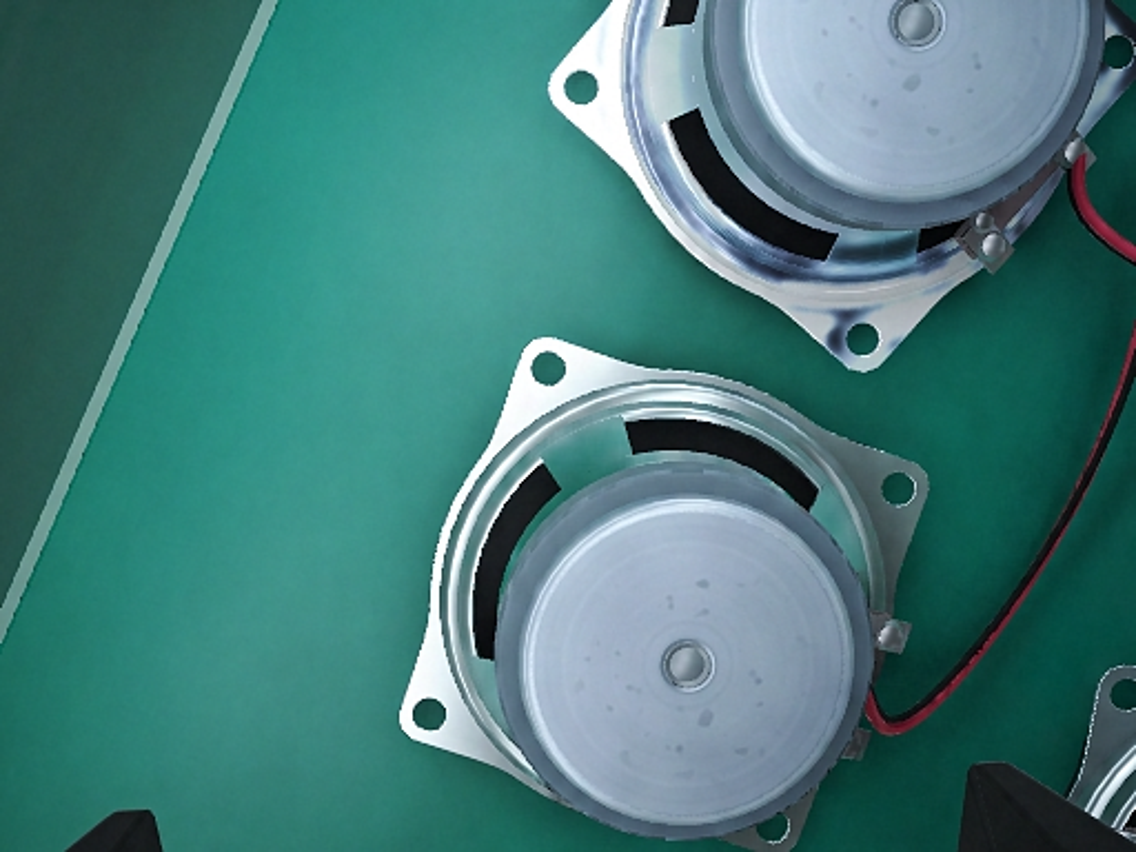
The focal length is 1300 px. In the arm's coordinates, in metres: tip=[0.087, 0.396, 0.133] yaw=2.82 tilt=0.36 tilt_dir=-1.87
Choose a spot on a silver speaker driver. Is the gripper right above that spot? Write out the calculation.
Silver speaker driver: at (668, 513)
Spot straight below the gripper: (558, 662)
Gap right in the image ≈ 0.014 m
Gap up in the image ≈ 0.017 m
Image right, in the arm's axes = (cos(yaw), sin(yaw)) = (cos(2.82), sin(2.82)) = (-0.949, 0.316)
Image up, in the arm's axes = (-sin(yaw), cos(yaw)) = (-0.316, -0.949)
Move = gap right * image right + gap up * image up = 0.014 * (-0.949, 0.316) + 0.017 * (-0.316, -0.949) = (-0.019, -0.012) m
Target = tip + move = (0.087, 0.396) + (-0.019, -0.012) = (0.068, 0.384) m
Length of the move = sqrt((-0.019)^2 + (-0.012)^2) = 0.022 m
Lined up (within 0.02 m)? 0.022 >= 0.02, so no
